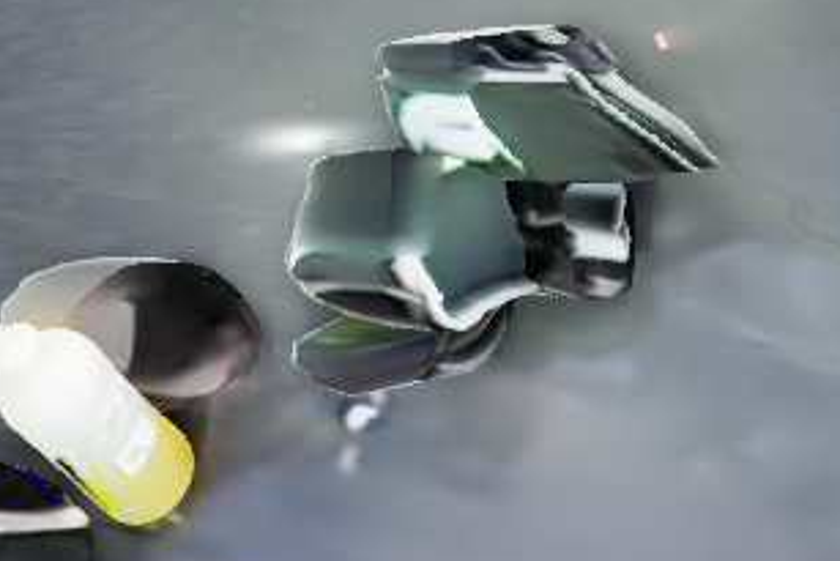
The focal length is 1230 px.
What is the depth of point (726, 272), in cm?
68.7
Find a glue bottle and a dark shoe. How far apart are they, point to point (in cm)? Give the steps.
Glue bottle: at (31, 373), depth ≈ 66.5 cm
Dark shoe: at (425, 272), depth ≈ 68.9 cm
Offset across the image ≈ 22.2 cm
Depth offset = 68.9 - 66.5 = 2.4 cm
Straight-line distance = sqrt(offset across the image^2 + depth offset^2) = sqrt(22.2^2 + 2.4^2) = 22.3 cm
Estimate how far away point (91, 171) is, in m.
0.979
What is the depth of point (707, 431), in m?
0.637
